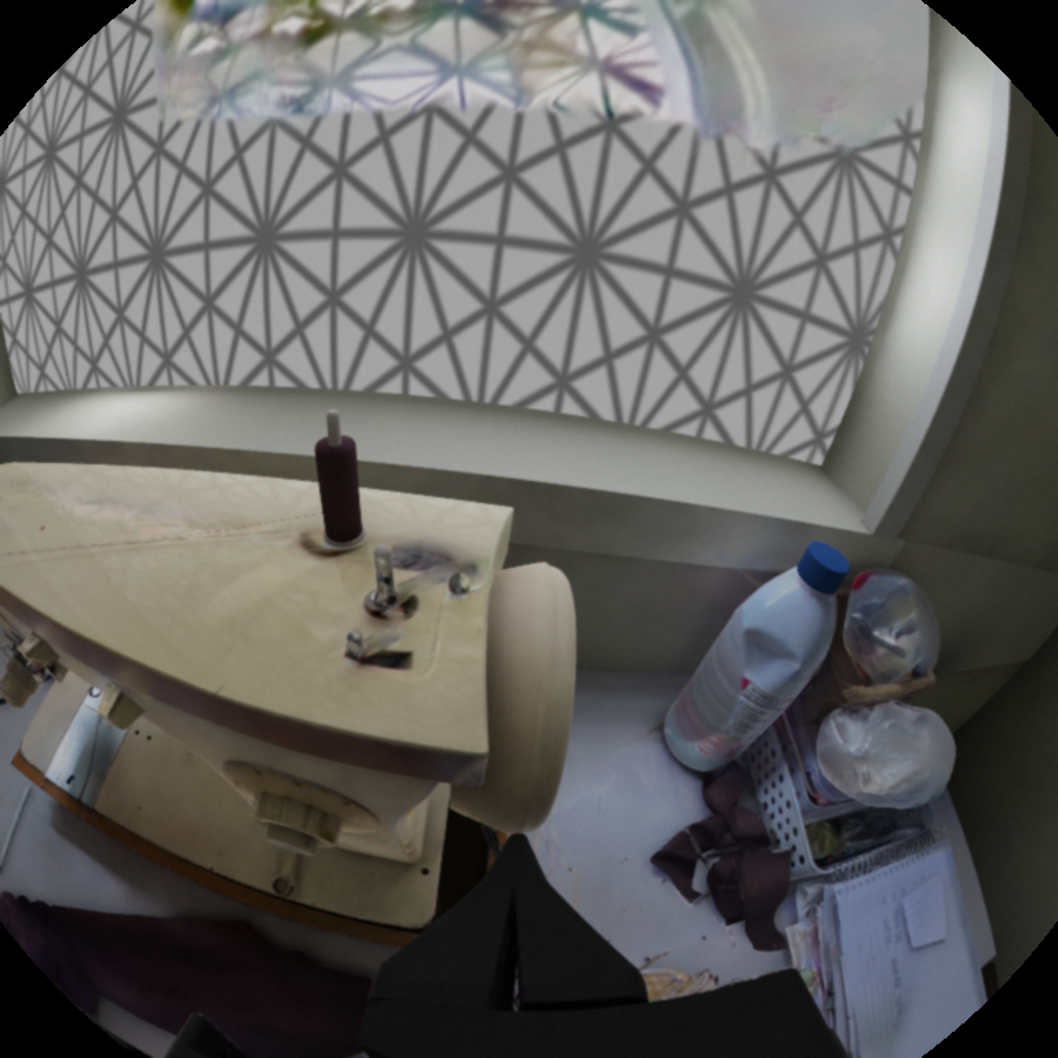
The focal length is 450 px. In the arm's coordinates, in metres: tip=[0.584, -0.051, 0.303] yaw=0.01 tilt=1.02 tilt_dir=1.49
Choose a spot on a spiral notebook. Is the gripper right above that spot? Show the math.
Spiral notebook: pixel (883, 901)
Spot straight below the gripper: (480, 906)
Error right in the picture ≈ 0.313 m
Error up in the picture ≈ -0.059 m
Picture right, in the arm's axes = (cos(yaw), sin(yaw)) = (cos(0.01), sin(0.01)) = (1.000, 0.010)
Picture up, in the arm's axes = (-sin(yaw), cos(yaw)) = (-0.010, 1.000)
Move = error right * picture right + error up * picture up = 0.313 * (1.000, 0.010) + (-0.059) * (-0.010, 1.000) = (0.314, -0.056) m
Goal = tip + move = (0.584, -0.051) + (0.314, -0.056) = (0.898, -0.107) m
Length of the move = sqrt(0.314^2 + (-0.056)^2) = 0.319 m
Lined up (within 0.02 m)? 0.319 >= 0.02, so no
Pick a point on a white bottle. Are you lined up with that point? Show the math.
White bottle: pixel (734, 700)
Spot straight below the gripper: (480, 906)
Error right in the picture ≈ 0.176 m
Error up in the picture ≈ 0.129 m
Picture right, in the arm's axes = (cos(yaw), sin(yaw)) = (cos(0.01), sin(0.01)) = (1.000, 0.010)
Picture up, in the arm's axes = (-sin(yaw), cos(yaw)) = (-0.010, 1.000)
Move = error right * picture right + error up * picture up = 0.176 * (1.000, 0.010) + 0.129 * (-0.010, 1.000) = (0.175, 0.131) m
Goal = tip + move = (0.584, -0.051) + (0.175, 0.131) = (0.759, 0.080) m
Length of the move = sqrt(0.175^2 + 0.131^2) = 0.219 m
Lined up (within 0.02 m)? 0.219 >= 0.02, so no
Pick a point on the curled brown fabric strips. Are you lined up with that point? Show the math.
Curled brown fabric strips: pixel (740, 882)
Spot straight below the gripper: (480, 906)
Error right in the picture ≈ 0.202 m
Error up in the picture ≈ 0.002 m
Picture right, in the arm's axes = (cos(yaw), sin(yaw)) = (cos(0.01), sin(0.01)) = (1.000, 0.010)
Picture up, in the arm's axes = (-sin(yaw), cos(yaw)) = (-0.010, 1.000)
Move = error right * picture right + error up * picture up = 0.202 * (1.000, 0.010) + 0.002 * (-0.010, 1.000) = (0.202, 0.004) m
Goal = tip + move = (0.584, -0.051) + (0.202, 0.004) = (0.786, -0.047) m
Length of the move = sqrt(0.202^2 + 0.004^2) = 0.202 m
Lined up (within 0.02 m)? 0.202 >= 0.02, so no
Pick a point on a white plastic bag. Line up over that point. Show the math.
White plastic bag: pixel (898, 768)
Spot straight below the gripper: (480, 906)
Error right in the picture ≈ 0.288 m
Error up in the picture ≈ 0.037 m
Picture right, in the arm's axes = (cos(yaw), sin(yaw)) = (cos(0.01), sin(0.01)) = (1.000, 0.010)
Picture up, in the arm's axes = (-sin(yaw), cos(yaw)) = (-0.010, 1.000)
Move = error right * picture right + error up * picture up = 0.288 * (1.000, 0.010) + 0.037 * (-0.010, 1.000) = (0.288, 0.040) m
Goal = tip + move = (0.584, -0.051) + (0.288, 0.040) = (0.872, -0.011) m
Length of the move = sqrt(0.288^2 + 0.040^2) = 0.291 m
Already lined up (within 0.02 m)? 0.291 >= 0.02, so no
